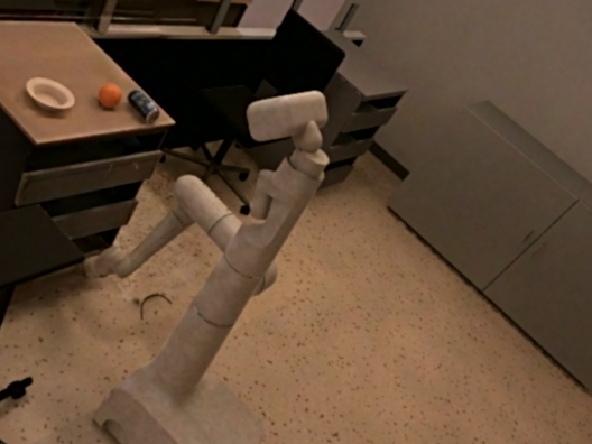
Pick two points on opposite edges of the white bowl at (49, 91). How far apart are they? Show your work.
Physical span ≈ 15.0 cm
Edges: (26, 83), (71, 105)
Apparent span = √((71 − 26)² + (105 − 83)²) = 50 px
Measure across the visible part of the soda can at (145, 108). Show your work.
Physical span ≈ 13.0 cm
Edges: (130, 92), (156, 119)
Apparent span = √((156 − 130)² + (119 − 92)²) = 37 px
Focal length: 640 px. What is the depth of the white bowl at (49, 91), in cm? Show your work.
Depth = focal length × physical span ÷ apparent span = 640 × 15.0 ÷ 50 = 192.0 cm
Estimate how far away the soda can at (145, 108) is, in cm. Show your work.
Depth = focal length × physical span ÷ apparent span = 640 × 13.0 ÷ 37 = 224.9 cm
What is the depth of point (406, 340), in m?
3.597
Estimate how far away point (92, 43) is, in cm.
249.4
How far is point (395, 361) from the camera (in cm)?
341.0
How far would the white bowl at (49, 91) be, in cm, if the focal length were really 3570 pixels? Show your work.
Depth = focal length × physical span ÷ apparent span = 3570 × 15.0 ÷ 50 = 1071.0 cm
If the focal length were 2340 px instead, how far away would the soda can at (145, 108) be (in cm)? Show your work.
Depth = focal length × physical span ÷ apparent span = 2340 × 13.0 ÷ 37 = 822.2 cm
